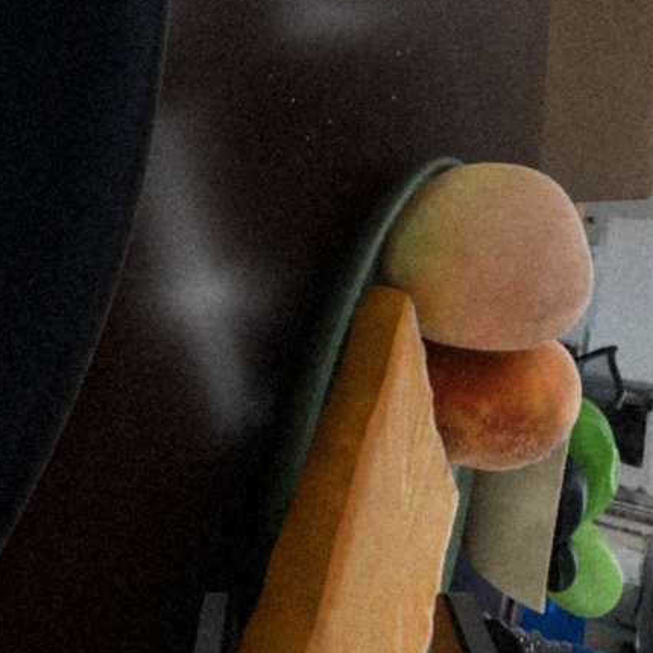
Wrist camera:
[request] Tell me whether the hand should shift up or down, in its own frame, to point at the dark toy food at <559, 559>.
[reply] Down.
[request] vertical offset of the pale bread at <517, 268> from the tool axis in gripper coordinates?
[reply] Up by 6.6 cm.
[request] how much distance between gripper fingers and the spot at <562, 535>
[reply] 30.9 cm.
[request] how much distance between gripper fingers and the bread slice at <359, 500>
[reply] 3.0 cm.
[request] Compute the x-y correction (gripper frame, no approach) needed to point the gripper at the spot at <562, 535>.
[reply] Right by 16.3 cm, then down by 13.6 cm.
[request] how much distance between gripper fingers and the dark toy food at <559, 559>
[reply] 31.5 cm.
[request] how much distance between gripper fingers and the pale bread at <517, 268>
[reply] 11.6 cm.
